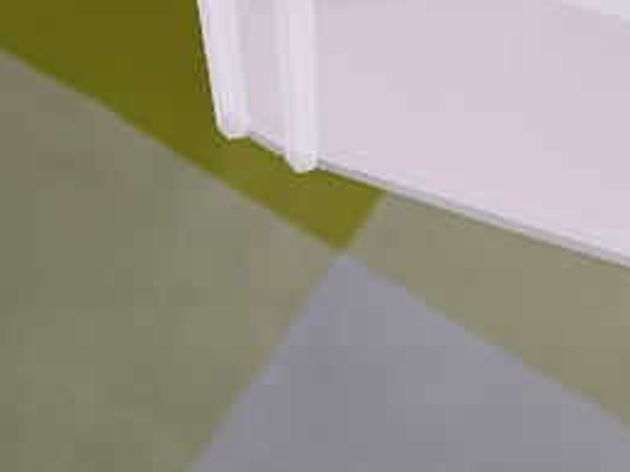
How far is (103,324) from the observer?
136mm

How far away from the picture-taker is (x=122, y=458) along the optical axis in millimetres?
131

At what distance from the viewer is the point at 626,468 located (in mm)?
135

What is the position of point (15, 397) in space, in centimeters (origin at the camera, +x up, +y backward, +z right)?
(-1.2, -13.2, -2.2)

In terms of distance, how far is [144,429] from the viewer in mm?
132

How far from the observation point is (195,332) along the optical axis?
0.446 feet

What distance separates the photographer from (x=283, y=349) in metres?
0.136

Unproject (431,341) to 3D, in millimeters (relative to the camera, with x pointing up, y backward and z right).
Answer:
(-8, -137, 9)

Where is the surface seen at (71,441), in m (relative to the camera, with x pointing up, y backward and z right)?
(-0.015, -0.131, -0.018)

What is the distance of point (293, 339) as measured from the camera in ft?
0.447

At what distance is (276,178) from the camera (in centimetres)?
14.2

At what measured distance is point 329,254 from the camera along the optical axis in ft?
0.458
